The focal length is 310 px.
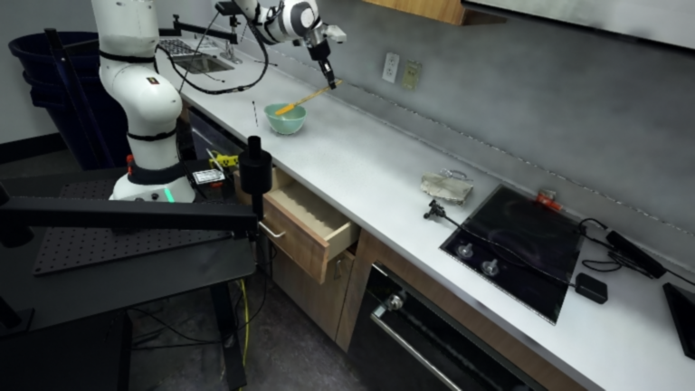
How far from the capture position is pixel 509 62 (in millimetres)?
1051

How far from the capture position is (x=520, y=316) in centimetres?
71.0

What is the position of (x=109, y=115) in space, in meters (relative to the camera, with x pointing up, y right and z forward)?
(0.501, -1.485, 1.923)

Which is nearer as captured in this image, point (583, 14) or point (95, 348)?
point (583, 14)

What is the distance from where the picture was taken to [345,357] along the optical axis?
1445 mm

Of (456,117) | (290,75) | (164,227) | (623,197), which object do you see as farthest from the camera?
(290,75)

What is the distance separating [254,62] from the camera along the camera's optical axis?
1906mm

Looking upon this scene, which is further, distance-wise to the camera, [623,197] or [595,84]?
[623,197]

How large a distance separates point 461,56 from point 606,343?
38.46 inches

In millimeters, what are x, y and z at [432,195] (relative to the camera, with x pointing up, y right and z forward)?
(-2, 284, 1033)

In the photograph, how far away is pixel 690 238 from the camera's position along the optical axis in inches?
35.35

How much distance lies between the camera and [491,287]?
2.513 ft

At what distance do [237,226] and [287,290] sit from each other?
4.211ft

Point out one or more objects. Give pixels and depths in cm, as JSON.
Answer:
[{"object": "beige folded cloth", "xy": [435, 187], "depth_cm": 105.1}]

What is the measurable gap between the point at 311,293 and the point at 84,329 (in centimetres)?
93.6

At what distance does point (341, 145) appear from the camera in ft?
4.044

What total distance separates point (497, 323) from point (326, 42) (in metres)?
0.992

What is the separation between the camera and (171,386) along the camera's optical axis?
1262 mm
